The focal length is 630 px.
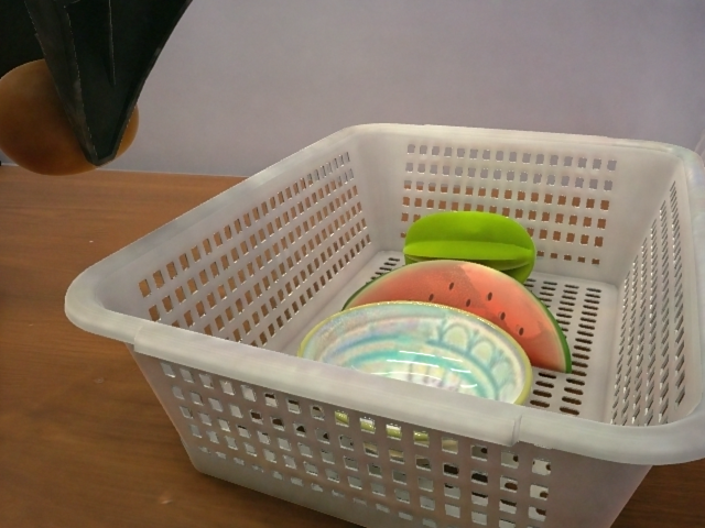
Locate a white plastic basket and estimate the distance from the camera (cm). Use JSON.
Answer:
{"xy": [593, 492], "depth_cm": 20.9}

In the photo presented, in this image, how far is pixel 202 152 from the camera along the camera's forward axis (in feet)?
2.617

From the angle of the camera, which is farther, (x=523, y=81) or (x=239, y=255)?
(x=523, y=81)

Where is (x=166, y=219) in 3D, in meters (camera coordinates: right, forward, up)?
(-0.193, 0.654, 0.046)

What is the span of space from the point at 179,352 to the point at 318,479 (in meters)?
0.091

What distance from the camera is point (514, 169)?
0.490 metres

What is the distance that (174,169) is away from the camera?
0.819 meters

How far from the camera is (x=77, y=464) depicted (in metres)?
0.328

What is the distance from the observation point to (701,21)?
60.0cm

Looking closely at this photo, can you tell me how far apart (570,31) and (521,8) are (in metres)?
0.054

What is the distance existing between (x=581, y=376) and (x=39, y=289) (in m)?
0.419

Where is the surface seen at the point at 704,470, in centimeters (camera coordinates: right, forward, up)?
(17.4, 31.1, -10.2)

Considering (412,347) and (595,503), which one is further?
(412,347)

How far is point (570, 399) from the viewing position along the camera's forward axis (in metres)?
0.364

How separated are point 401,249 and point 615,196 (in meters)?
0.173

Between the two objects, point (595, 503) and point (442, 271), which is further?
point (442, 271)

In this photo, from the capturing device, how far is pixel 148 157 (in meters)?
0.821

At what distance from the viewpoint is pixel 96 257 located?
0.570 metres
